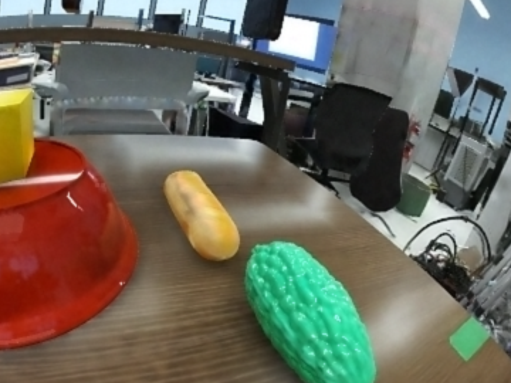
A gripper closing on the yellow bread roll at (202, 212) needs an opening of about 0.030 m.
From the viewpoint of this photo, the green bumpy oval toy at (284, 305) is 0.130 m away.
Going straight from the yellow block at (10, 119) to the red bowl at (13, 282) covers 0.072 m.
